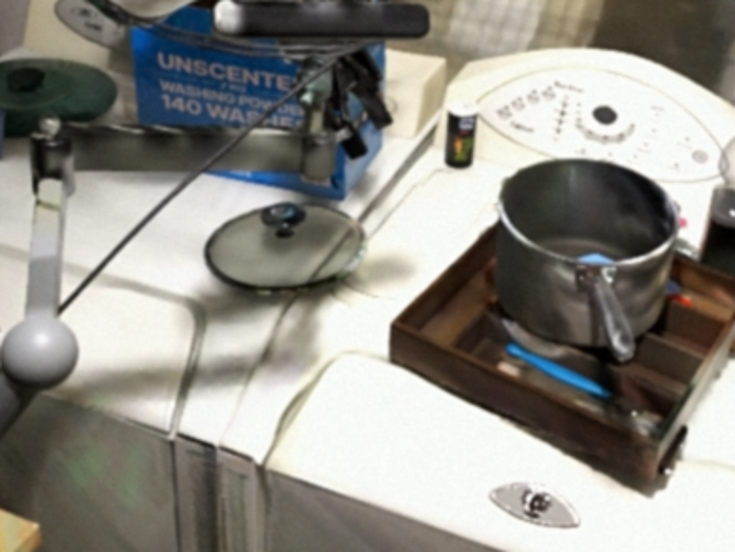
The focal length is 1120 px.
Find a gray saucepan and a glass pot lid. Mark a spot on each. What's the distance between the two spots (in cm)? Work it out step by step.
Gray saucepan: at (609, 308), depth ≈ 102.2 cm
Glass pot lid: at (298, 245), depth ≈ 132.8 cm
Offset in the image plane ≈ 34.1 cm
Depth offset = 132.8 - 102.2 = 30.6 cm
Distance = √(offset in the image plane² + depth offset²) = √(34.1² + 30.6²) = 45.8 cm
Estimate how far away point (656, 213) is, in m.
1.235
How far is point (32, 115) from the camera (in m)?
1.570
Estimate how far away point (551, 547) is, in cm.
109.1
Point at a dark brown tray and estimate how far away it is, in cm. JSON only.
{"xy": [449, 351], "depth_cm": 114.7}
